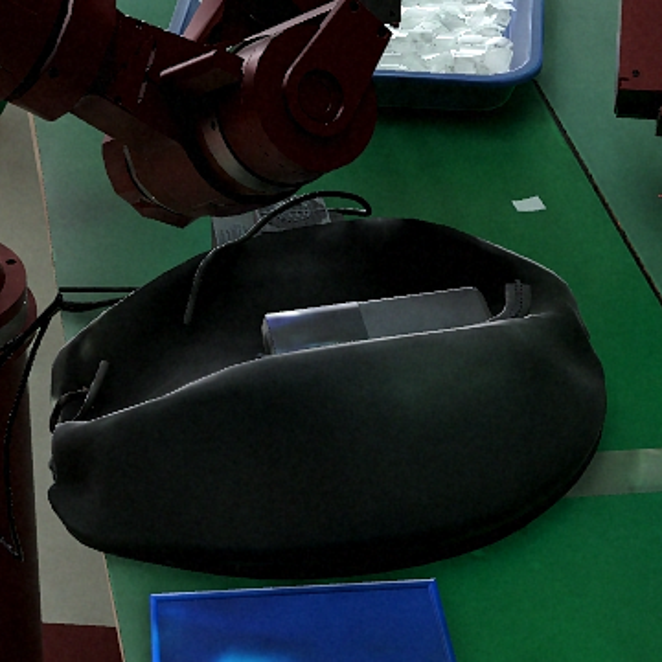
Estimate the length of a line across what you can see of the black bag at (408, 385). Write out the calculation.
Real size ≈ 29.8 cm
Opposite edges: (51, 385), (604, 385)
Size in the image = 604 − 51 = 553 px
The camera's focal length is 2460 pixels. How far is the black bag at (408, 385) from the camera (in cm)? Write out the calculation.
Distance = focal length × real size ÷ size in the image = 2460 × 29.8 ÷ 553 = 132.6 cm
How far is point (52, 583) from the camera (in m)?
2.444
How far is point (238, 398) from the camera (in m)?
1.223
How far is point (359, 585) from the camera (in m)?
1.191
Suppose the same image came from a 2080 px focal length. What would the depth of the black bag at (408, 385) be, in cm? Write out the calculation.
Distance = focal length × real size ÷ size in the image = 2080 × 29.8 ÷ 553 = 112.1 cm
